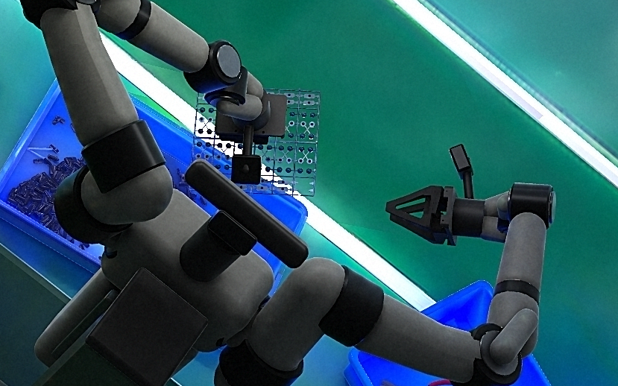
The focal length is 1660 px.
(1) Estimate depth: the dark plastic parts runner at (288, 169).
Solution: 2.49m
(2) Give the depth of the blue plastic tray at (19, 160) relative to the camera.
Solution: 2.55m
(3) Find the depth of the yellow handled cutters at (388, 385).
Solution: 2.67m
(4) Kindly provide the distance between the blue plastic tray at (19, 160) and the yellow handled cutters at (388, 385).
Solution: 0.69m
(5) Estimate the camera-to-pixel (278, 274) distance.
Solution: 2.61m
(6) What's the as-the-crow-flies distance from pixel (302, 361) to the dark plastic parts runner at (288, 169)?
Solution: 0.41m
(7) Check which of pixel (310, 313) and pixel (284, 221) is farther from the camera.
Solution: Pixel (284, 221)
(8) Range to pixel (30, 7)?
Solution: 2.04m
